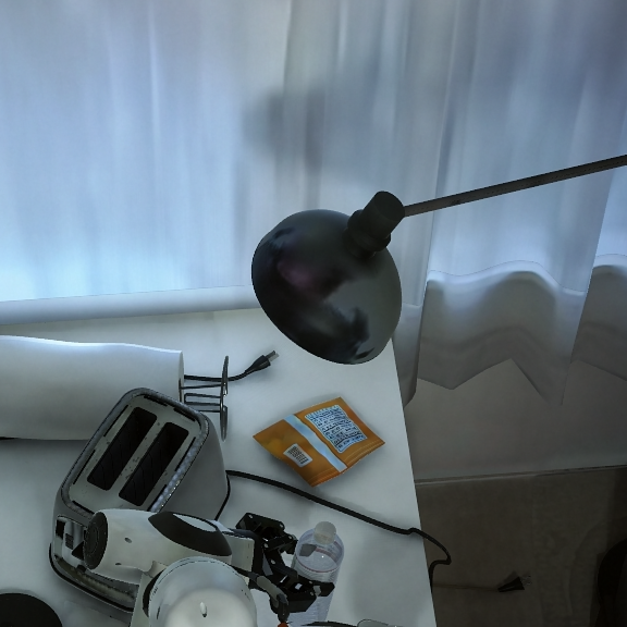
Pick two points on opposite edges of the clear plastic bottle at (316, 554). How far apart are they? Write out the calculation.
Actual size: about 5.9 cm
Endpoints: (295, 549), (341, 562)
Size in pixels = sqrt((341 - 295)^2 + (562 - 549)^2) = 48 px
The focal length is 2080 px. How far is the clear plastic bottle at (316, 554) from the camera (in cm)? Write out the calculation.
Distance from the camera = focal length * actual size / size in pixels = 2080 * 5.9 / 48 = 255.7 cm
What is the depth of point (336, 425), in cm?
291.1
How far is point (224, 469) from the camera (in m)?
2.84
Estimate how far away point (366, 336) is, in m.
2.37
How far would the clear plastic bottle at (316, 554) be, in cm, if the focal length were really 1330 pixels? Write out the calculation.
Distance from the camera = focal length * actual size / size in pixels = 1330 * 5.9 / 48 = 163.5 cm
